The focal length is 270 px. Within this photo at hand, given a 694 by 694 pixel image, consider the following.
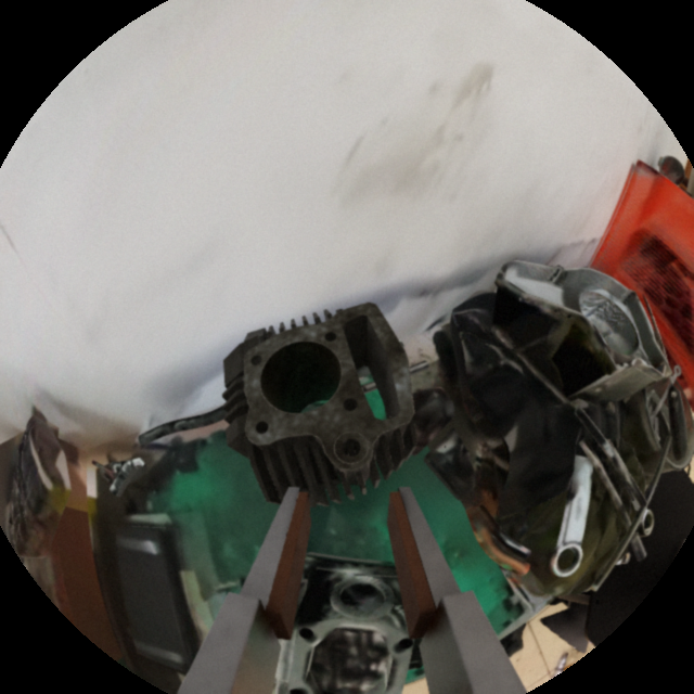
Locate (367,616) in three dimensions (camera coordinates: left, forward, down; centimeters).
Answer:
(-1.1, 9.3, 14.6)

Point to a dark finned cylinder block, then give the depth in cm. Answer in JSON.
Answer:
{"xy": [274, 424], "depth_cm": 15.3}

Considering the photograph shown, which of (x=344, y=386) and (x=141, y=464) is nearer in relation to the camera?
(x=344, y=386)

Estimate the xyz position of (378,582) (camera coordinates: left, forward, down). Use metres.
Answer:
(-0.020, 0.121, 0.147)

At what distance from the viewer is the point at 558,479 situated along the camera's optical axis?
0.15m

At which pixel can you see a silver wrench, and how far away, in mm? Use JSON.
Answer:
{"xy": [581, 463], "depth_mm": 162}

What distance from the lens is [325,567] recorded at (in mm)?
139

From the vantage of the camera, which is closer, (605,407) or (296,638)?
(296,638)

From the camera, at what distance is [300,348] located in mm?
194

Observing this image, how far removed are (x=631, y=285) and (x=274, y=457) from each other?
0.62 meters

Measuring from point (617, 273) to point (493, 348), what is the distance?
40.4cm

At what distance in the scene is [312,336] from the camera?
0.623ft

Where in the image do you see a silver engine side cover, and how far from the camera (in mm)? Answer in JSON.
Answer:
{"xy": [595, 308], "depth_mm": 212}

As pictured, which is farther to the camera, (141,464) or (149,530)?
(141,464)

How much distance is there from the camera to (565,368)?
199 millimetres

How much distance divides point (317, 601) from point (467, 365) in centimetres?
22.7

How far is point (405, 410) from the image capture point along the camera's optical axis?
153 millimetres

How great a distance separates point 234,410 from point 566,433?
0.867 feet

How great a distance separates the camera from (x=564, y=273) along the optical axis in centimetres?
20.4

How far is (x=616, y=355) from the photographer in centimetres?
15.2
